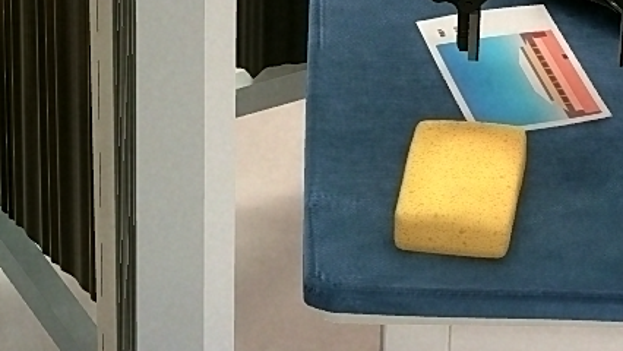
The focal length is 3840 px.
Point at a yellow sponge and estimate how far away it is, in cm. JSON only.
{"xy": [451, 198], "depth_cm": 229.9}
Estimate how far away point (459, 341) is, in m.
2.328
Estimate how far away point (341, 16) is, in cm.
252.6
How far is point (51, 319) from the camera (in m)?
3.154
